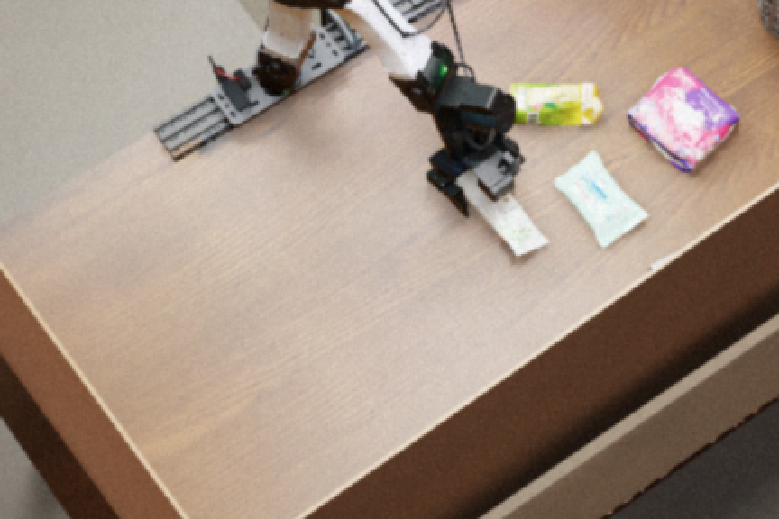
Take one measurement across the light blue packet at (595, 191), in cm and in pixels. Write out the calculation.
Physical span ≈ 12.8 cm
Edge pixels: (575, 165), (626, 232)
Span in pixels = √((626 − 575)² + (232 − 165)²) = 84 px
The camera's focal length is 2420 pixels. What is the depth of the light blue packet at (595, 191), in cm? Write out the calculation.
Depth = focal length × physical span / span in pixels = 2420 × 12.8 / 84 = 368.8 cm
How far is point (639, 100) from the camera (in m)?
3.661
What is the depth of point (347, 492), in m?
2.605
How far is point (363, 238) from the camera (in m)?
3.552
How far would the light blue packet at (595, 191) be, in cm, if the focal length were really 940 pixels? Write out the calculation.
Depth = focal length × physical span / span in pixels = 940 × 12.8 / 84 = 143.2 cm
